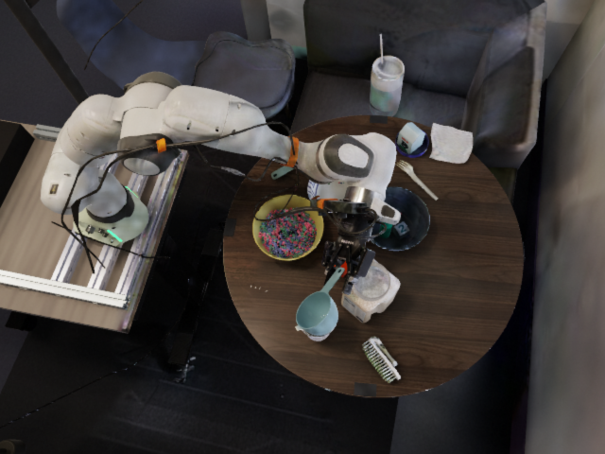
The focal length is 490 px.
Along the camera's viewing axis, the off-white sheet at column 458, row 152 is 4.4 ft out.
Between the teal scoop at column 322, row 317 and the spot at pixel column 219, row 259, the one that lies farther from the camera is the spot at pixel column 219, row 259.
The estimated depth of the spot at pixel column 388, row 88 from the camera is 6.8 ft.
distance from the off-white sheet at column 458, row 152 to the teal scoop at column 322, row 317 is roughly 2.0 ft
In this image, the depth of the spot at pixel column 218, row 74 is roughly 7.4 ft.
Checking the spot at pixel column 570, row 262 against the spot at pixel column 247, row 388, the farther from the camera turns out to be the spot at pixel column 247, row 388.
